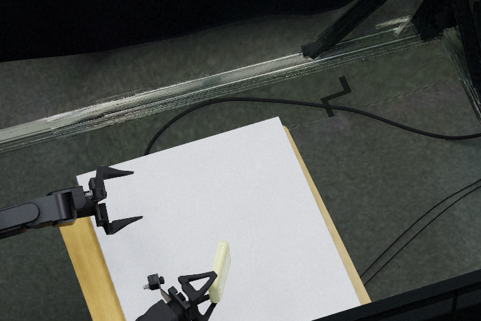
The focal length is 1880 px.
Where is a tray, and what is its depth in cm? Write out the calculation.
Location: (225, 260)
Endpoints: (212, 302), (227, 242)
Size in the image = √((227 - 212)² + (302 - 242)²) = 62 px
Real size ≈ 13.0 cm
Depth = focal length · real size / size in the image = 1880 · 13.0 / 62 = 394.2 cm
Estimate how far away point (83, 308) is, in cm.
496.4
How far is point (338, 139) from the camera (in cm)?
522.1
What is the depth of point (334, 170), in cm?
516.2
